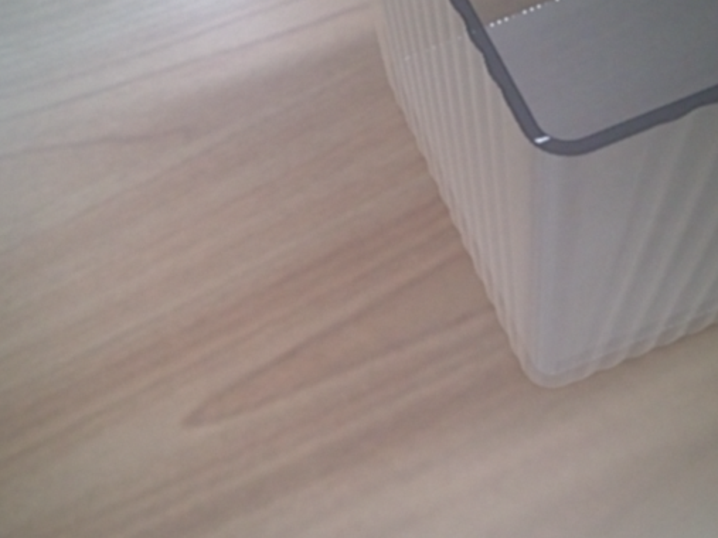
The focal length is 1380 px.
the spot at [94, 27] distance from viewpoint (millimeters) ... 299
the spot at [421, 249] distance from viewpoint (millimeters) ... 274
the spot at [643, 520] distance from viewpoint (millimeters) ... 252
the spot at [29, 282] distance from viewpoint (millimeters) ... 278
the spot at [139, 316] distance from viewpoint (millimeters) ... 274
